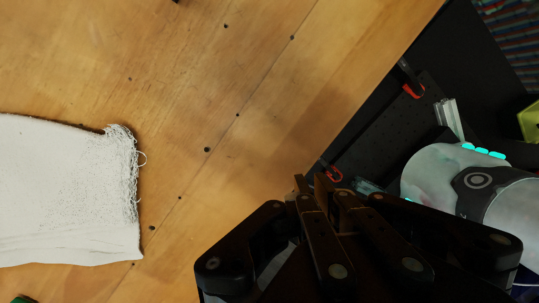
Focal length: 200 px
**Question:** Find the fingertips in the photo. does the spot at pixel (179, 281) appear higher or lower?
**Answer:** lower

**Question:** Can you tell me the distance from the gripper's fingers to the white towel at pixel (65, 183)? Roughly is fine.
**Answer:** 34cm

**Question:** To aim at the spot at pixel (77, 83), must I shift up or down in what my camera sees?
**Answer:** up

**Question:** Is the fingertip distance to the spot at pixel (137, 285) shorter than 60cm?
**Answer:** yes

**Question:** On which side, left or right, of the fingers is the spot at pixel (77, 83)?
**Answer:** left

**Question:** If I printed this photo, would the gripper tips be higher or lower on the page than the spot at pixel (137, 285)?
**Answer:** higher

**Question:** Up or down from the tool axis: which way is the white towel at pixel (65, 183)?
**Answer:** down

